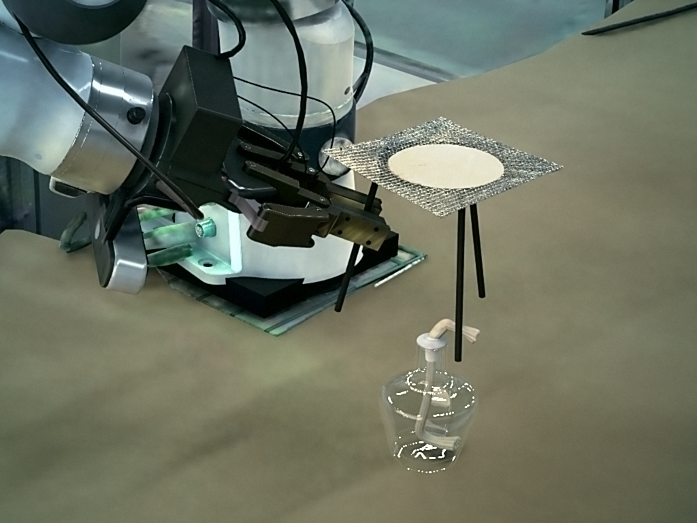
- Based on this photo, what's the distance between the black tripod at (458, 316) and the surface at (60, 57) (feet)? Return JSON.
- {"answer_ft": 1.1}
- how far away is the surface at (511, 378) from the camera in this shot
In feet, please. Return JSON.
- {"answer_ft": 6.3}
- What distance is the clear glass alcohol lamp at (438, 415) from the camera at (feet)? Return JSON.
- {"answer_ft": 5.7}
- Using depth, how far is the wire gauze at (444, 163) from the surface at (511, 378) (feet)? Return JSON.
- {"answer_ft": 0.9}
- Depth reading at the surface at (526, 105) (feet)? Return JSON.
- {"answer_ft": 7.9}
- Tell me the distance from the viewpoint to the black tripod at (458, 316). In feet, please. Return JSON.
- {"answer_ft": 5.6}
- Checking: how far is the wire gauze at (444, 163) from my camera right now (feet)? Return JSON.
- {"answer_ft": 5.6}
